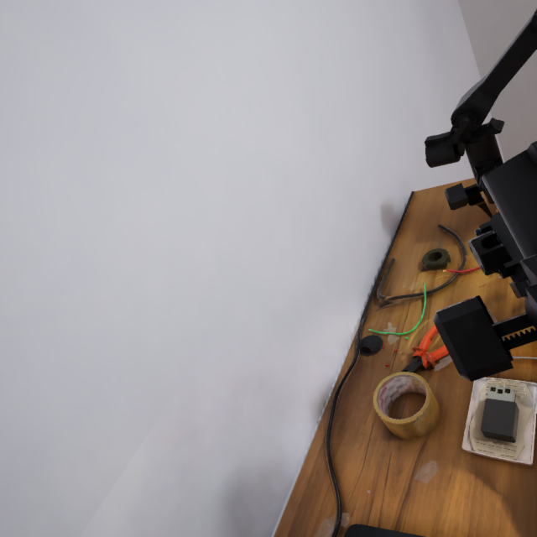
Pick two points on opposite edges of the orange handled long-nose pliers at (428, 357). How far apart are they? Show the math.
Actual size ≈ 4.6 cm
Edges: (416, 346), (435, 364)
Size in pixels = √((435 − 416)² + (364 − 346)²) = 26 px
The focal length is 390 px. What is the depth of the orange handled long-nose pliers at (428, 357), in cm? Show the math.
Depth = focal length × actual size ÷ size in pixels = 390 × 4.6 ÷ 26 = 69.0 cm
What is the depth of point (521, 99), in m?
1.967
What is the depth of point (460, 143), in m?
0.794
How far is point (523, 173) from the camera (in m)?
0.212
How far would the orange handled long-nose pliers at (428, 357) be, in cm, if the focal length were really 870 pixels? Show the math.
Depth = focal length × actual size ÷ size in pixels = 870 × 4.6 ÷ 26 = 153.9 cm
